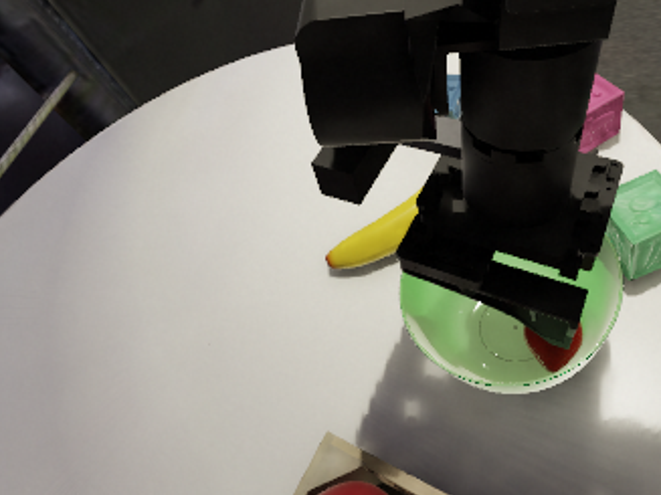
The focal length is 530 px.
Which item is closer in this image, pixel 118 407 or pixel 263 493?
pixel 263 493

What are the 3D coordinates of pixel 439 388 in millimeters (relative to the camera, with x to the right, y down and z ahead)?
(90, 112, 425)

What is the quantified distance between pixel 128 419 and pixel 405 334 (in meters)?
0.27

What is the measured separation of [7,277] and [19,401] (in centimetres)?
19.8

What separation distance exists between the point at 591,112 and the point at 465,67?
306mm

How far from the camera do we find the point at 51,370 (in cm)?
59.8

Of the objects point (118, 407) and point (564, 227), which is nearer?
point (564, 227)

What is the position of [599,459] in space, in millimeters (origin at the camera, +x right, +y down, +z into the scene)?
(185, 144, 355)

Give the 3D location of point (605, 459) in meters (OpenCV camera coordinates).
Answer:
(0.189, 0.144, 0.354)

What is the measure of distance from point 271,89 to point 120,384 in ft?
1.40

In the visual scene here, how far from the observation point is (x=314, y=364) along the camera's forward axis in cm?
48.1

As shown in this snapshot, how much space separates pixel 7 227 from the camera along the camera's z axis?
790mm

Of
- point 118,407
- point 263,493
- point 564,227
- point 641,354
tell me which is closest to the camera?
point 564,227

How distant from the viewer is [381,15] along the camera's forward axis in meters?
0.19

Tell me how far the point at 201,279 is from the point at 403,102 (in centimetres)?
42.9

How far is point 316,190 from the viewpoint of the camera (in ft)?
1.98

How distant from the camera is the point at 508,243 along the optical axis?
0.861ft

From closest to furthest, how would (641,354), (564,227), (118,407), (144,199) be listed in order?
(564,227) → (641,354) → (118,407) → (144,199)

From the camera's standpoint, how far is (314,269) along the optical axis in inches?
21.32

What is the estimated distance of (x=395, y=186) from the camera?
56.4cm

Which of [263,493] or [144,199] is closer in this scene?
[263,493]

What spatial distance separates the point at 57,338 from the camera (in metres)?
0.62
